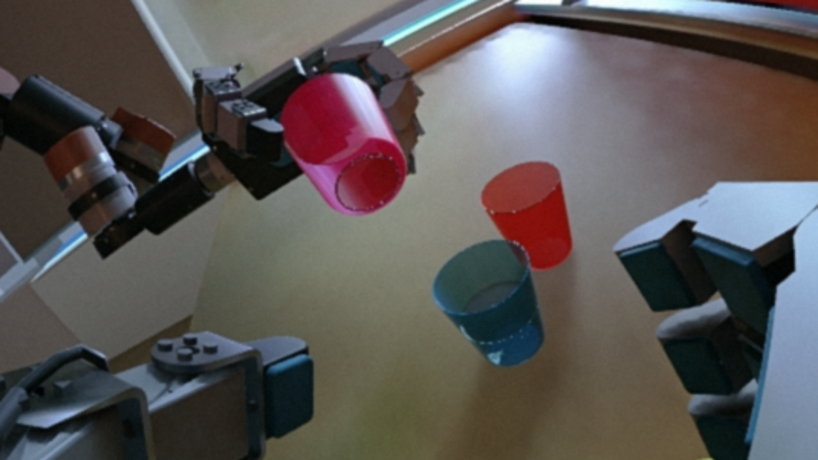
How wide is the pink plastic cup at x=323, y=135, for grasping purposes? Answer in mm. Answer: It's about 66 millimetres across.
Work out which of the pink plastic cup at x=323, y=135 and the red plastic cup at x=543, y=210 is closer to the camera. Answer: The nearer one is the pink plastic cup.
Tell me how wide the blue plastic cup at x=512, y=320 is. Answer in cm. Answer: Looks like 6.9 centimetres.
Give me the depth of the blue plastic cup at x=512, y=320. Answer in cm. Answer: I'd say 32.8 centimetres.
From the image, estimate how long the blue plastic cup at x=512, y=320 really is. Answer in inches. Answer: It's 4.0 inches long.
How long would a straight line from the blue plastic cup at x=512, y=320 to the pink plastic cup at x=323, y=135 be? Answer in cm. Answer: I get 18.2 centimetres.
